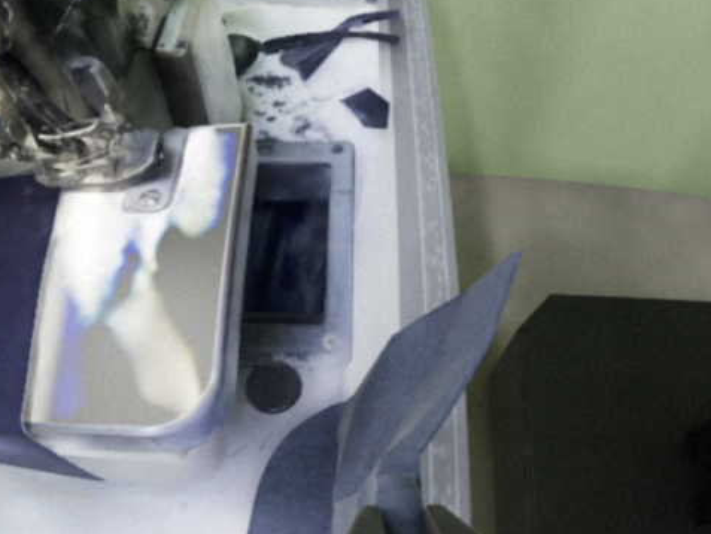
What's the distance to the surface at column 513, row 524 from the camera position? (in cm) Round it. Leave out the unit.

78

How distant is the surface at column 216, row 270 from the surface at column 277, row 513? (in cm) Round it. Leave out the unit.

12

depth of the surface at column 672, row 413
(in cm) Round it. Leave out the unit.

77

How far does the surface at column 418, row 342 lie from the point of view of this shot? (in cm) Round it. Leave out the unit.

20

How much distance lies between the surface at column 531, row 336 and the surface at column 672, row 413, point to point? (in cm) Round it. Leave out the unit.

26

